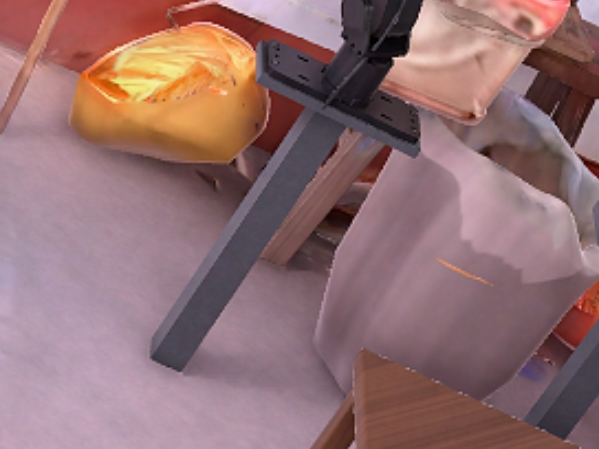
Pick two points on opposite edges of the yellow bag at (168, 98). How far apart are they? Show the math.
Real size ≈ 17.2 cm
Opposite edges: (168, 29), (168, 160)
Apparent size = 160 - 29 = 131 px
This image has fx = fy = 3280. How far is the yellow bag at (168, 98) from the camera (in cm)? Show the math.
Depth = focal length * real size / apparent size = 3280 * 17.2 / 131 = 430.7 cm
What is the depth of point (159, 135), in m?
4.213
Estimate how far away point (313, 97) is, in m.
3.741
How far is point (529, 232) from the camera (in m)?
3.961
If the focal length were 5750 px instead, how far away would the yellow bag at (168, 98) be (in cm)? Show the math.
Depth = focal length * real size / apparent size = 5750 * 17.2 / 131 = 755.0 cm
